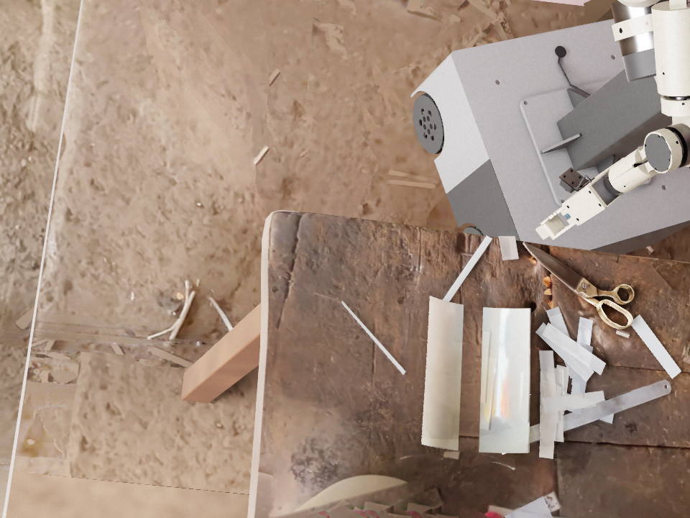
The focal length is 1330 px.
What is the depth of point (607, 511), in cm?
209.0
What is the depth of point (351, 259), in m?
2.03
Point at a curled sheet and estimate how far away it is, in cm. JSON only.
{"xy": [499, 359], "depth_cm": 208.0}
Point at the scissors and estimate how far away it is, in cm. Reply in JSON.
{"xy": [566, 277], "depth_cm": 216.5}
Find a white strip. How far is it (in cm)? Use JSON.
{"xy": [599, 368], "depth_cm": 214.7}
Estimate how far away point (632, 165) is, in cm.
180.0
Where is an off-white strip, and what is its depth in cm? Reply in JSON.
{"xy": [568, 403], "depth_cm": 210.8}
